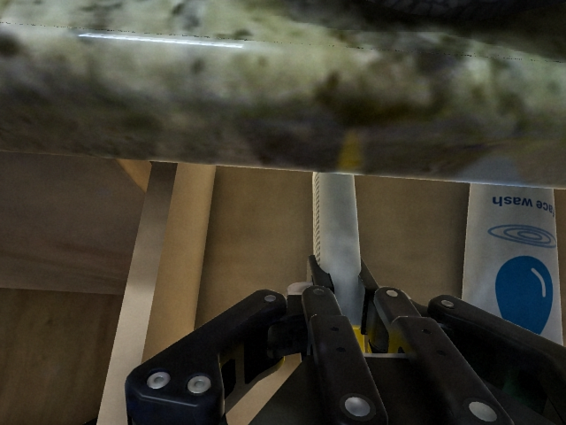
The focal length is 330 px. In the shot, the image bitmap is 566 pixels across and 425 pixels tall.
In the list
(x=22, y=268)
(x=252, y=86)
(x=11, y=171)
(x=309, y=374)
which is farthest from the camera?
(x=22, y=268)

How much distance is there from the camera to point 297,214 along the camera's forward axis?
20.2 cm

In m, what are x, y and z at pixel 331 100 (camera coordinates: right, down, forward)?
(0.009, -0.021, 0.061)

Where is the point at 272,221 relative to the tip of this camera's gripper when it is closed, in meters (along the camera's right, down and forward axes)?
(-0.032, -0.025, 0.030)

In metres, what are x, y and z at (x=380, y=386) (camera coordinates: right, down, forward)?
(0.024, 0.043, 0.081)

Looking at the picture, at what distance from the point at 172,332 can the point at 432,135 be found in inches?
4.92

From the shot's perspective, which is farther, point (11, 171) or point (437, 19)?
point (11, 171)

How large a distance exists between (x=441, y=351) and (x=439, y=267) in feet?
0.394

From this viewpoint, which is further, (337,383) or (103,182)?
(103,182)

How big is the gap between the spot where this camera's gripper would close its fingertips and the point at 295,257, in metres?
0.030

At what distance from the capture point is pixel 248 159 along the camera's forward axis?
0.262ft

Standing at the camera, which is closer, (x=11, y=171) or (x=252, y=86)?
(x=252, y=86)

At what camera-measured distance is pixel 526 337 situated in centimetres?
9.9

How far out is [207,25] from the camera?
60 mm

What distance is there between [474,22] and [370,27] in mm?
20

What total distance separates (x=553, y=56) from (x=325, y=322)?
0.079 meters

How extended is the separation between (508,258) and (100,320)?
895 mm

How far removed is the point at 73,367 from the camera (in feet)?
2.555

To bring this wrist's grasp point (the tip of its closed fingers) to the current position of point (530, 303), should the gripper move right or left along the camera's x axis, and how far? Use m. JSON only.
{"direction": "right", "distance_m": 0.098}

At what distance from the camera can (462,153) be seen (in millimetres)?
72

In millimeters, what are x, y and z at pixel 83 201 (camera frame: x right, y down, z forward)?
(-119, -7, 197)

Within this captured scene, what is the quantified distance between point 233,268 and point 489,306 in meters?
0.136

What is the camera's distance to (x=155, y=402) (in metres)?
0.072

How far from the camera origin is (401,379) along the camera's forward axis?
8.4 cm

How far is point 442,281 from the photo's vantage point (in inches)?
7.51

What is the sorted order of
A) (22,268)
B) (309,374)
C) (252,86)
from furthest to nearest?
(22,268) → (309,374) → (252,86)

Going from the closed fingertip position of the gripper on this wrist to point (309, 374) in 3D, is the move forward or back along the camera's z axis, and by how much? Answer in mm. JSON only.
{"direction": "back", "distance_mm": 85}
